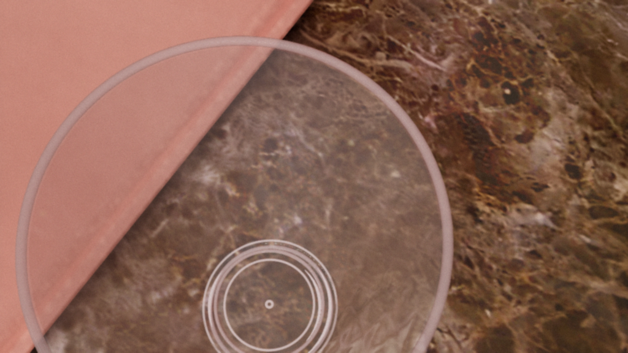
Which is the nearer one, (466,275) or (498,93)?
(466,275)

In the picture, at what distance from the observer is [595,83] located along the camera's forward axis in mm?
295

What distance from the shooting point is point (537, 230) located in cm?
27.6

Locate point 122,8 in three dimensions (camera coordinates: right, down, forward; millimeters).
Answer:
(-83, -73, 299)

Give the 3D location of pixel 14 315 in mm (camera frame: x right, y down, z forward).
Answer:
(-114, 53, 260)

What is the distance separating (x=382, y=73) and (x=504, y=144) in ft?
0.195

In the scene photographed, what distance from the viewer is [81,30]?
295mm

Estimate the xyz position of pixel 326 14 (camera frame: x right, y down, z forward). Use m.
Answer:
(0.006, -0.072, 0.303)

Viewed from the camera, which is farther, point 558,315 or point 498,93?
point 498,93

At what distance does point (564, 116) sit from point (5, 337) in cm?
24.0

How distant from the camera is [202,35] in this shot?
0.295 meters

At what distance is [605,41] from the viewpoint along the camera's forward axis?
0.300 m

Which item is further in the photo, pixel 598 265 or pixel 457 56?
pixel 457 56

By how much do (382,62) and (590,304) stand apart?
0.130m

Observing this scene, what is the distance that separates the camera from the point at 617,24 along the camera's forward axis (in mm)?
303

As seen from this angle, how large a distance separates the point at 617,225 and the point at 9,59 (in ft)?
0.858

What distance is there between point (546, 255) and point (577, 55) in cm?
9.1

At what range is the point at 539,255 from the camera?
27.3 centimetres

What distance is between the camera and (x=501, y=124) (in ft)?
0.947

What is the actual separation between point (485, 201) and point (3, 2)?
22.3cm

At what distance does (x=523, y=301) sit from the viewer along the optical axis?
0.878 feet
